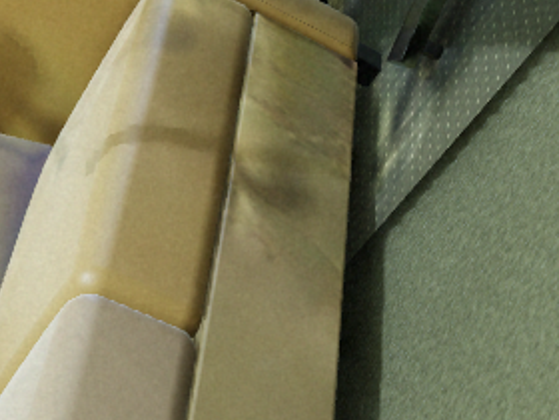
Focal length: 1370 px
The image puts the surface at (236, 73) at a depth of 2.19 m.
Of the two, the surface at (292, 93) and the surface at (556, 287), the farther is the surface at (292, 93).
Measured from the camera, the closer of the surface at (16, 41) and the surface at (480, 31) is the surface at (480, 31).
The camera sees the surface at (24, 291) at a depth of 1.99 m.
